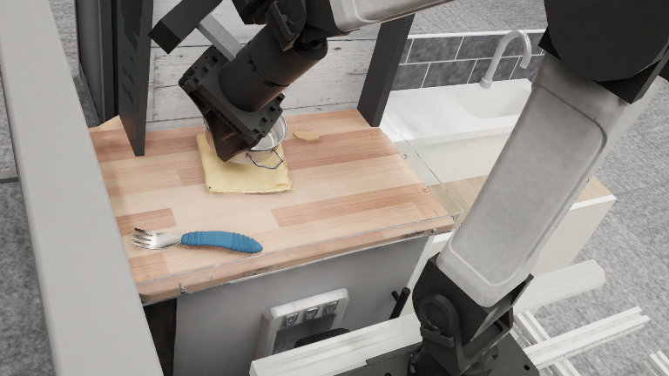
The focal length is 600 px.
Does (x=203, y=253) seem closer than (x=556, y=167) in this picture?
No

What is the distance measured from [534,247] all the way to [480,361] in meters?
0.134

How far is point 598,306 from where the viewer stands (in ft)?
5.147

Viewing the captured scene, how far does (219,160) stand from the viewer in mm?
745

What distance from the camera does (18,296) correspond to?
4.048ft

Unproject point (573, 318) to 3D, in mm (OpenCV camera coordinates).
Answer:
(601, 327, 1520)

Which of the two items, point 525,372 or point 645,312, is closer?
point 525,372

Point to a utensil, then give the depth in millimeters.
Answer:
(238, 243), 643 millimeters

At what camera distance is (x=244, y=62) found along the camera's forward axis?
0.570 m

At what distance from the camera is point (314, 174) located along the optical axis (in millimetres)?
778

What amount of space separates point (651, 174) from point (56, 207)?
217.4cm

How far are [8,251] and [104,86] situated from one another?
1.416 feet

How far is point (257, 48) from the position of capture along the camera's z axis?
0.556 m

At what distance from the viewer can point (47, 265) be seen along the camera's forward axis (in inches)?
12.19

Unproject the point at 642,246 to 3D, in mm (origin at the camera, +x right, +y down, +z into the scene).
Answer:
(914, 175, 1796)

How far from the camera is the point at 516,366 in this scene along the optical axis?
593 mm

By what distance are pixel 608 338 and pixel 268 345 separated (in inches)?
16.15

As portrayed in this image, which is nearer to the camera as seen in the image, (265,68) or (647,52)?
(647,52)
